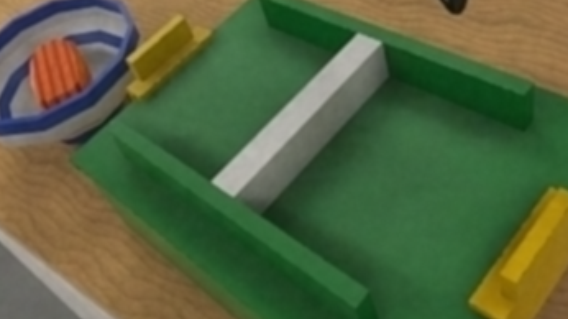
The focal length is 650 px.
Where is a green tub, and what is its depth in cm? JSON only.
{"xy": [468, 216], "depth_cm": 24.9}
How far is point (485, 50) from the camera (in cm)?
38.7
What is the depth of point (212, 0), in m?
0.50
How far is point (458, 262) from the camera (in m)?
0.24
